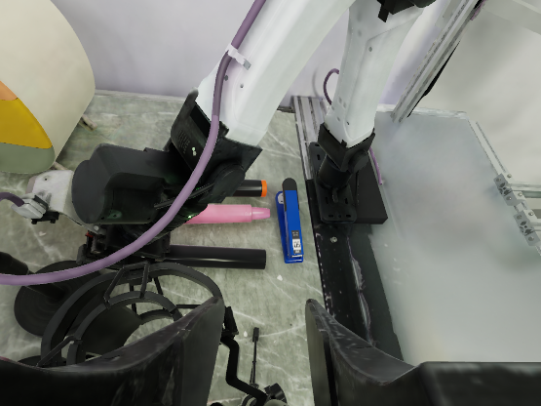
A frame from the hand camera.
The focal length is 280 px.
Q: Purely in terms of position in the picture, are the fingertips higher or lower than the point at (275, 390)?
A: higher
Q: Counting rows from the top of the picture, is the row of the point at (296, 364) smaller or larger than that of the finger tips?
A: larger
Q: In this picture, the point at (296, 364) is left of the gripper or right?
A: right
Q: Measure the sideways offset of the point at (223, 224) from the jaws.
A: 102 millimetres to the left
